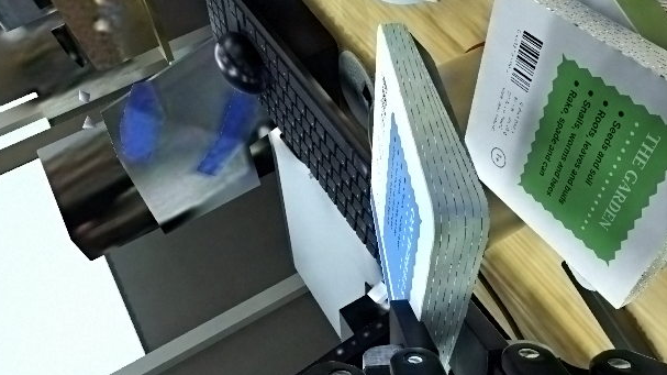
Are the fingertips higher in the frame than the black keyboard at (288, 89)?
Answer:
no
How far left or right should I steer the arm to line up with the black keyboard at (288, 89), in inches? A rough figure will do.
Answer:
left 3
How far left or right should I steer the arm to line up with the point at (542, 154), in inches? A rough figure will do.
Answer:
right 2
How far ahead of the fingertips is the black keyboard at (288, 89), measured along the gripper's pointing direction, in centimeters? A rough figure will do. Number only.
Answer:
41
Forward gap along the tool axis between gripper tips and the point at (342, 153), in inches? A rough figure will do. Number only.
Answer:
13
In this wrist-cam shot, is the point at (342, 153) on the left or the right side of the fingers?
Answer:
left
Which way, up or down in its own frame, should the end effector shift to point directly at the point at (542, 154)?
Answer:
up
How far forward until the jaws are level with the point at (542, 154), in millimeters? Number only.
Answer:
57
